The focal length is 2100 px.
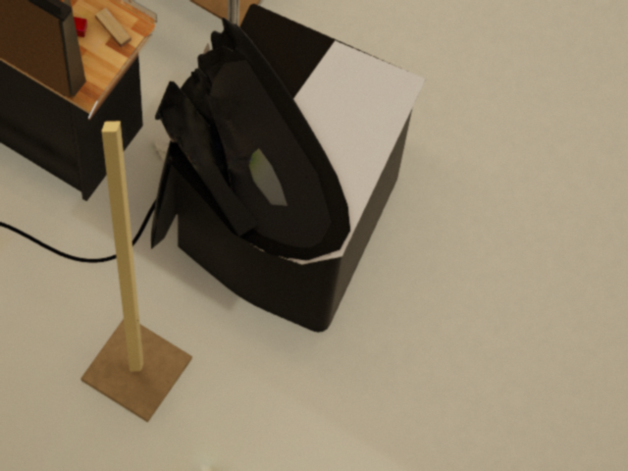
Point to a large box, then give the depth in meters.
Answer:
(318, 72), 4.463 meters

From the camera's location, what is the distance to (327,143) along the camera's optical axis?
4.40 meters

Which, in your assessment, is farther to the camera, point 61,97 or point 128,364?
point 128,364

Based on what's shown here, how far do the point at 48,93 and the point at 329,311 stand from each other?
2.609ft

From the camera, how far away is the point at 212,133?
14.251 feet

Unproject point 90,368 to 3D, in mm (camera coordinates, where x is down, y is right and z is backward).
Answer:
(297, -498, -4685)

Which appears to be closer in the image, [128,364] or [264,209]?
[264,209]

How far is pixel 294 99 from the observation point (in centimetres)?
443.6

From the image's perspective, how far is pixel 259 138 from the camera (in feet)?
14.25

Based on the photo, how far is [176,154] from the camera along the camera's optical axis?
4.36m

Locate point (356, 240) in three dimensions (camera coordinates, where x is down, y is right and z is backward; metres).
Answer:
(0.012, 0.093, -4.564)

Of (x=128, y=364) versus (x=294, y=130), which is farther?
(x=128, y=364)

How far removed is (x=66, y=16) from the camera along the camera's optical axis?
402.3 centimetres

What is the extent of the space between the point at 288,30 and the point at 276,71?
0.10 m

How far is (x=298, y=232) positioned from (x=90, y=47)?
1.946ft

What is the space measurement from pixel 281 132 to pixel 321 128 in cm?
10.5

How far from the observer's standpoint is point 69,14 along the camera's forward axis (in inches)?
158.73

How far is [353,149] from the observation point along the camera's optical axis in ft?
14.43
